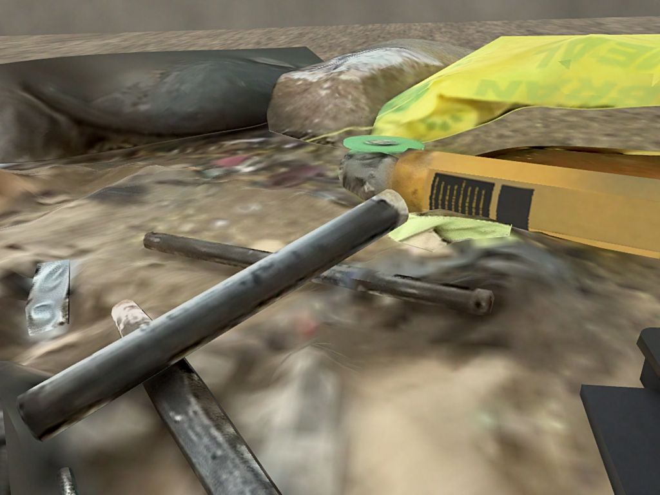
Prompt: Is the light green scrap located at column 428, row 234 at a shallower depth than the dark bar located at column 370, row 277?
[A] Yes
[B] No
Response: B

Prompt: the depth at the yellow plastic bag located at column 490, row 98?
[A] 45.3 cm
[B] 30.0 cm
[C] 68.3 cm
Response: C

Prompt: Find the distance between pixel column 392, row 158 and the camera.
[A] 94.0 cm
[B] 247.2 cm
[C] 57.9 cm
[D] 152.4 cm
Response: C

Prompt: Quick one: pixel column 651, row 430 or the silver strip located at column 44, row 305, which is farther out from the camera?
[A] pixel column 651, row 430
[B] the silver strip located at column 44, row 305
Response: B

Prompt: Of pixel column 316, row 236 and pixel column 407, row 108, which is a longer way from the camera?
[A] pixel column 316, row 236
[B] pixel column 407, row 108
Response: B

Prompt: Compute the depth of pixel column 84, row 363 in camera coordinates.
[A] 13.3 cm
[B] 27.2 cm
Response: B

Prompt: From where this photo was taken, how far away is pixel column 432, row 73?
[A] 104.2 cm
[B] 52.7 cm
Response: A

